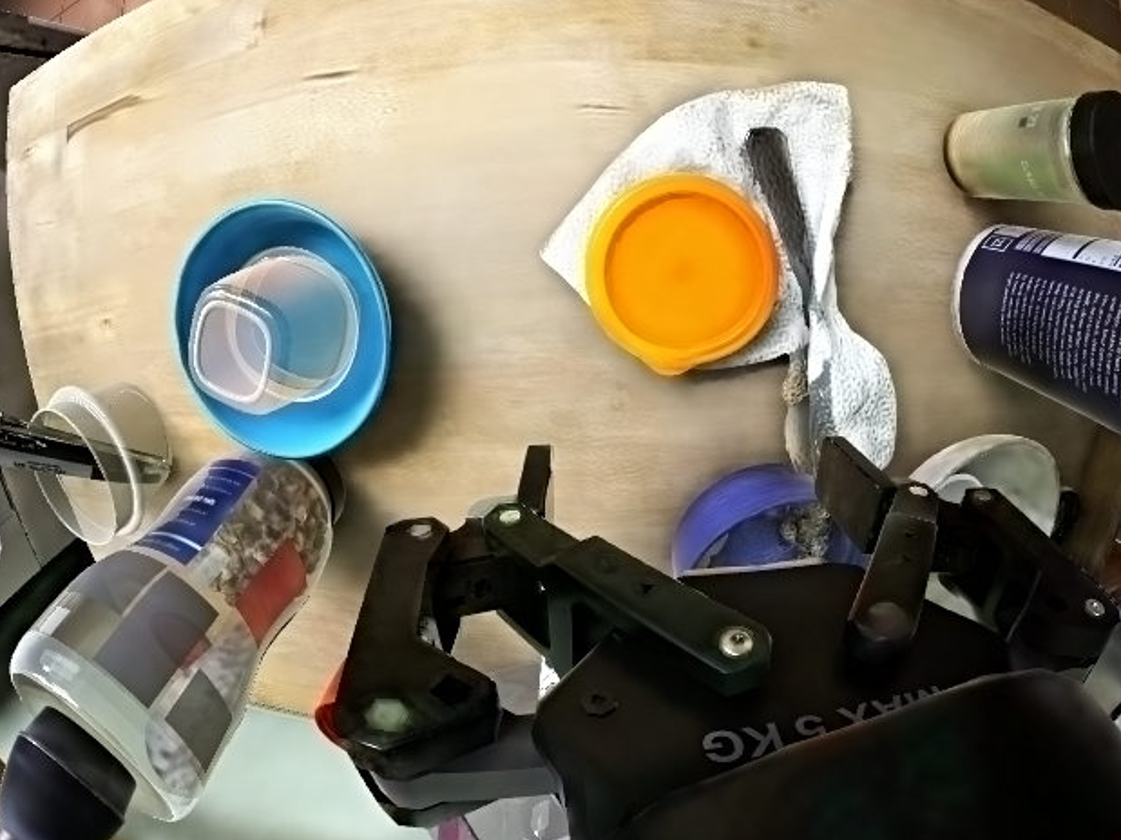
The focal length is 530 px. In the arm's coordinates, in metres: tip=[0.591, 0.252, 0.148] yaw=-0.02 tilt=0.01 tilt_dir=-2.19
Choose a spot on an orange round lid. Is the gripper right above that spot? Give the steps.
Orange round lid: pixel (661, 279)
Spot straight below the gripper: (650, 374)
Gap right in the picture: about 0.000 m
Gap up in the picture: about 0.049 m
Picture right, in the arm's axes = (cos(yaw), sin(yaw)) = (cos(-0.02), sin(-0.02)) = (1.000, -0.020)
Picture up, in the arm's axes = (-sin(yaw), cos(yaw)) = (0.020, 1.000)
Move = gap right * picture right + gap up * picture up = 0.000 * (1.000, -0.020) + 0.049 * (0.020, 1.000) = (0.001, 0.049) m
Goal = tip + move = (0.591, 0.252) + (0.001, 0.049) = (0.592, 0.301) m
Length of the move = sqrt(0.001^2 + 0.049^2) = 0.049 m
Lined up (within 0.02 m)? 0.049 >= 0.02, so no
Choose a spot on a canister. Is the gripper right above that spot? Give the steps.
Canister: pixel (1053, 305)
Spot straight below the gripper: (650, 374)
Gap right in the picture: about 0.170 m
Gap up in the picture: about 0.055 m
Picture right, in the arm's axes = (cos(yaw), sin(yaw)) = (cos(-0.02), sin(-0.02)) = (1.000, -0.020)
Picture up, in the arm's axes = (-sin(yaw), cos(yaw)) = (0.020, 1.000)
Move = gap right * picture right + gap up * picture up = 0.170 * (1.000, -0.020) + 0.055 * (0.020, 1.000) = (0.171, 0.052) m
Goal = tip + move = (0.591, 0.252) + (0.171, 0.052) = (0.762, 0.304) m
Length of the move = sqrt(0.171^2 + 0.052^2) = 0.179 m
Lined up (within 0.02 m)? 0.179 >= 0.02, so no
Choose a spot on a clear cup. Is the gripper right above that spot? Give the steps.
Clear cup: pixel (256, 355)
Spot straight below the gripper: (650, 374)
Gap right in the picture: about -0.157 m
Gap up in the picture: about 0.032 m
Picture right, in the arm's axes = (cos(yaw), sin(yaw)) = (cos(-0.02), sin(-0.02)) = (1.000, -0.020)
Picture up, in the arm's axes = (-sin(yaw), cos(yaw)) = (0.020, 1.000)
Move = gap right * picture right + gap up * picture up = -0.157 * (1.000, -0.020) + 0.032 * (0.020, 1.000) = (-0.156, 0.035) m
Goal = tip + move = (0.591, 0.252) + (-0.156, 0.035) = (0.435, 0.287) m
Length of the move = sqrt((-0.156)^2 + 0.035^2) = 0.160 m
Lined up (within 0.02 m)? 0.160 >= 0.02, so no
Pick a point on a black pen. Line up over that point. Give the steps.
Black pen: pixel (53, 446)
Spot straight below the gripper: (650, 374)
Gap right in the picture: about -0.340 m
Gap up in the picture: about -0.015 m
Picture right, in the arm's axes = (cos(yaw), sin(yaw)) = (cos(-0.02), sin(-0.02)) = (1.000, -0.020)
Picture up, in the arm's axes = (-sin(yaw), cos(yaw)) = (0.020, 1.000)
Move = gap right * picture right + gap up * picture up = -0.340 * (1.000, -0.020) + (-0.015) * (0.020, 1.000) = (-0.340, -0.008) m
Goal = tip + move = (0.591, 0.252) + (-0.340, -0.008) = (0.251, 0.244) m
Length of the move = sqrt((-0.340)^2 + (-0.008)^2) = 0.340 m
Lined up before moving (within 0.02 m)? 0.340 >= 0.02, so no
